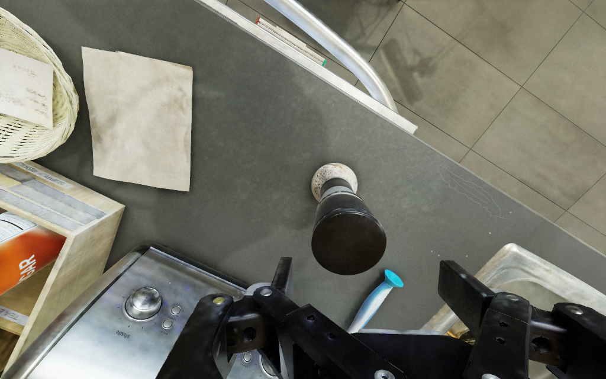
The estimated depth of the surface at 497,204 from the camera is 34.1 cm.
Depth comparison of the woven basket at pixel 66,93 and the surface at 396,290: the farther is the surface at 396,290.
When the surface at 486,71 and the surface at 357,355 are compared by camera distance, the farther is the surface at 486,71.
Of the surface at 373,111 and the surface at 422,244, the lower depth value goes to the surface at 373,111.
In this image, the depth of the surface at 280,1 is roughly 34.0 cm.
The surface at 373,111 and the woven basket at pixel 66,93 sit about 33.0 cm from each other.
